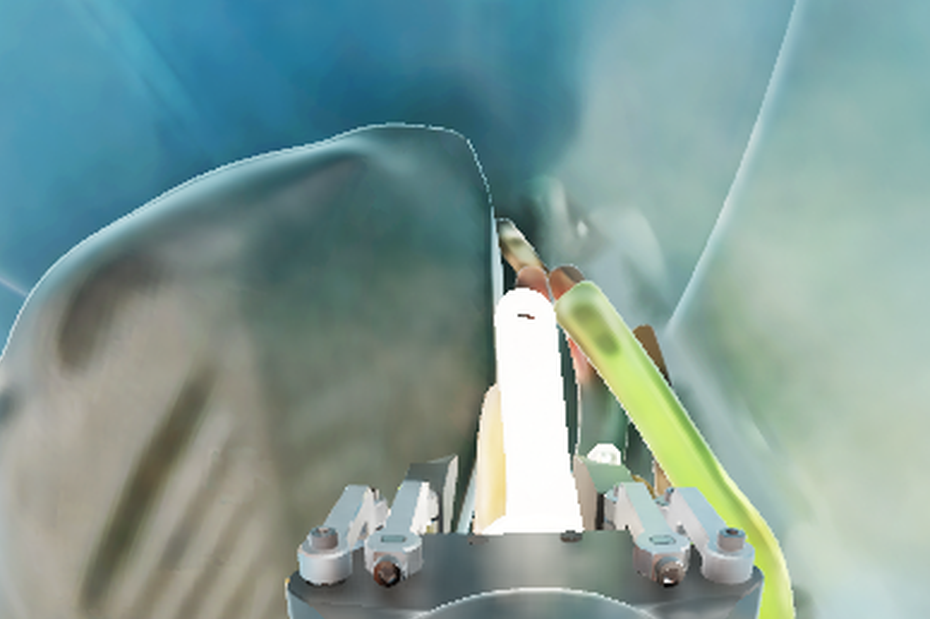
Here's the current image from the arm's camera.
Report fingertip-to-point at (327,41) range. Measure in centimetres. Round it. Use a full sentence.
Answer:
The Euclidean distance from the gripper fingertips to the point at (327,41) is 18 centimeters.
Report fingertip-to-point at (432,274) range. Measure in centimetres. Round it. Use a full sentence.
Answer:
The Euclidean distance from the gripper fingertips to the point at (432,274) is 8 centimeters.
Report fingertip-to-point at (37,262) range. Measure in centimetres. Round it. Use a full sentence.
Answer:
The Euclidean distance from the gripper fingertips to the point at (37,262) is 22 centimeters.
